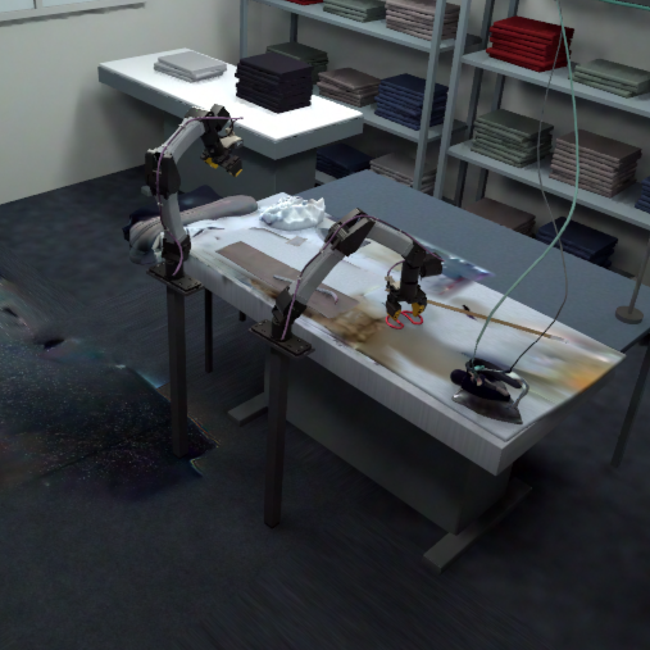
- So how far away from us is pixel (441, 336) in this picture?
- Estimated at 268 centimetres.
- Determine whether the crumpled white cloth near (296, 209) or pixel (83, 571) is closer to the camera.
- Pixel (83, 571) is closest.
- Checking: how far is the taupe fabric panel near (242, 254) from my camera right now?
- Somewhere near 305 centimetres.
